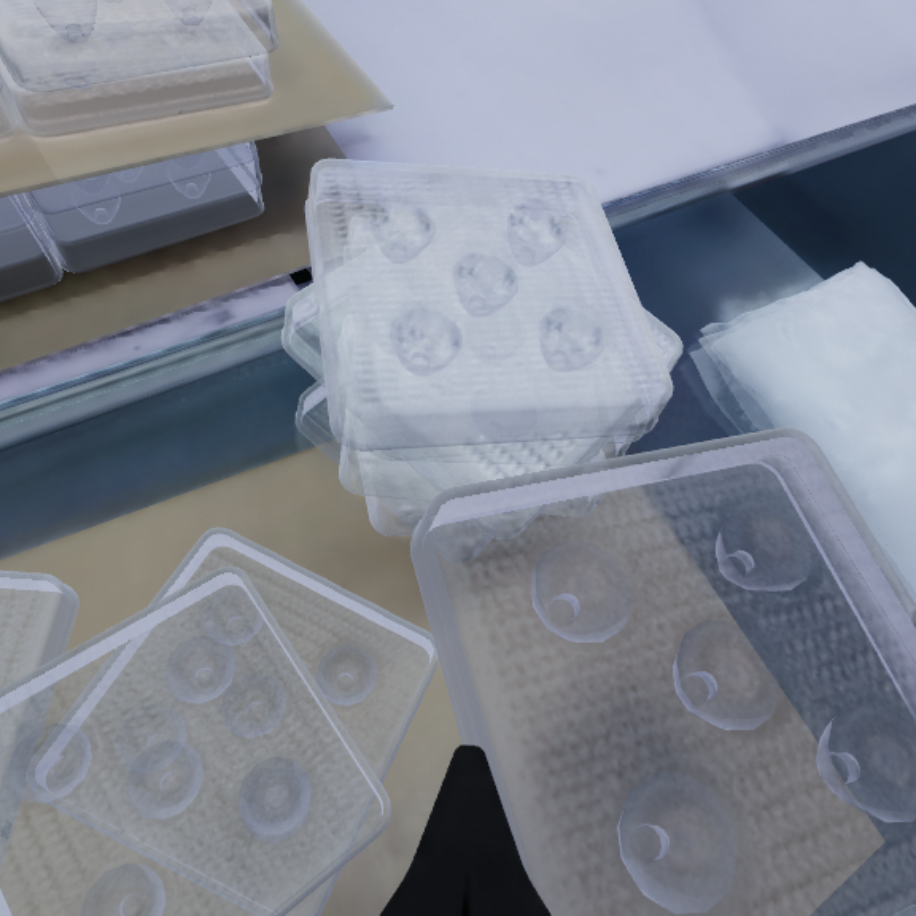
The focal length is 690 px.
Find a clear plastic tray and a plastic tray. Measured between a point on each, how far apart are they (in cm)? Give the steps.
Clear plastic tray: pixel (255, 762), depth ≈ 21.0 cm
Plastic tray: pixel (406, 258), depth ≈ 21.0 cm
Offset across the image ≈ 16.0 cm
Depth offset = 21.0 - 21.0 = 0.0 cm
Total distance = √(offset across the image² + depth offset²) = √(16.0² + 0.0²) = 16.0 cm
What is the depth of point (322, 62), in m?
0.328
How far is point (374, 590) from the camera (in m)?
0.281
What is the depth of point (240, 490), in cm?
29.0
